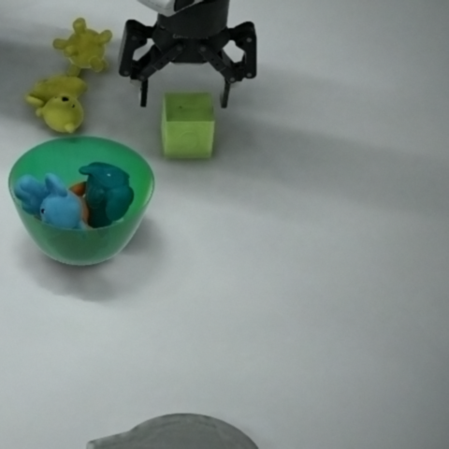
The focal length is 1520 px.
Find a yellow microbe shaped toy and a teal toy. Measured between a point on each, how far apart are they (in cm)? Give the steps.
Yellow microbe shaped toy: pixel (92, 54), depth ≈ 181.1 cm
Teal toy: pixel (102, 199), depth ≈ 158.6 cm
Offset in the image plane ≈ 17.7 cm
Depth offset = 181.1 - 158.6 = 22.5 cm
Distance = √(offset in the image plane² + depth offset²) = √(17.7² + 22.5²) = 28.6 cm
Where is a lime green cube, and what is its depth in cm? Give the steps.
Location: (188, 133)
Edges: (188, 92), (188, 158)
Span in pixels = 158 - 92 = 66 px
Real span ≈ 7.4 cm
Distance = focal length × real span / span in pixels = 1520 × 7.4 / 66 = 170.4 cm
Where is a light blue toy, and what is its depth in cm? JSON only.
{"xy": [45, 202], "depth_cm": 152.3}
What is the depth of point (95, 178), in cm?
158.7
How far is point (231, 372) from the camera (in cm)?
148.6
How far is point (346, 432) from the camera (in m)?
1.43
